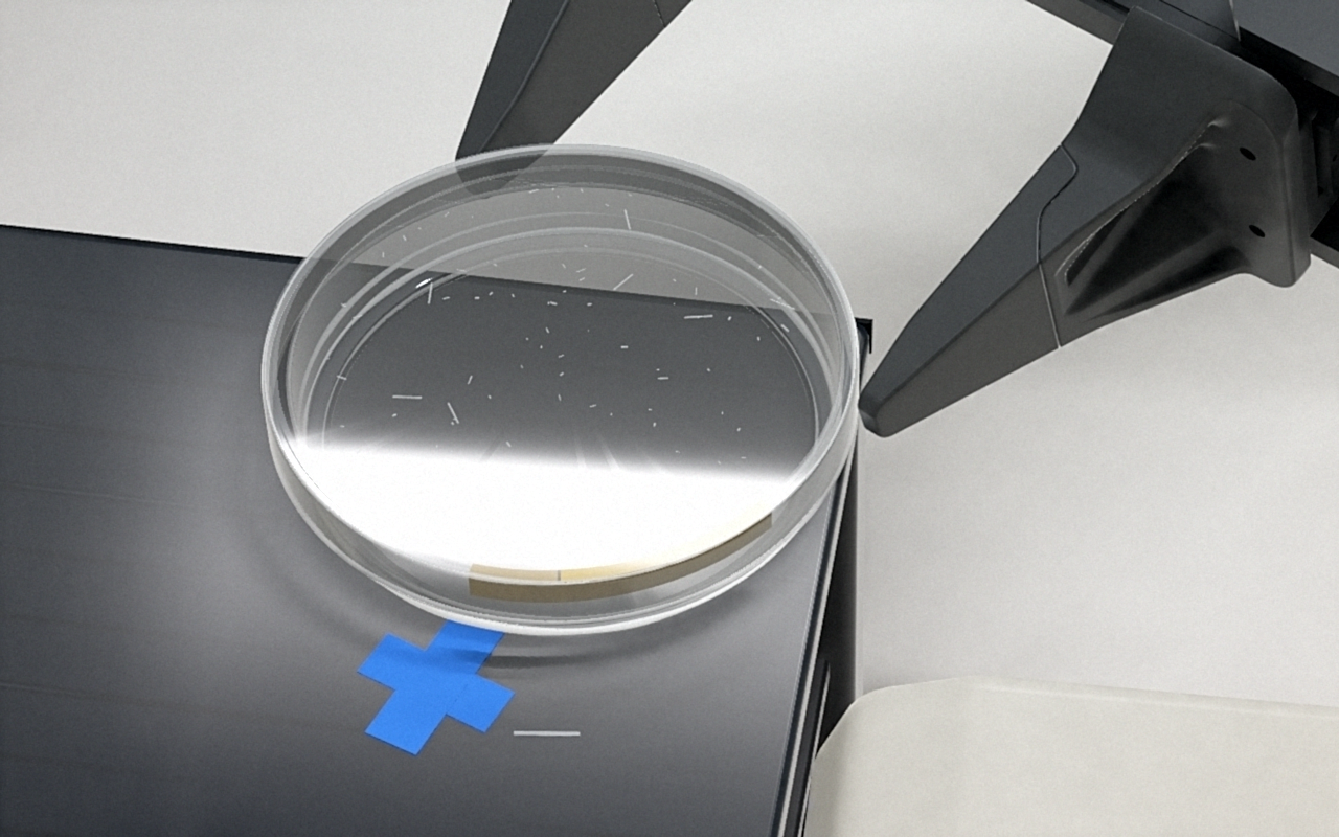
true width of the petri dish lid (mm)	92
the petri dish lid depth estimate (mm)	538
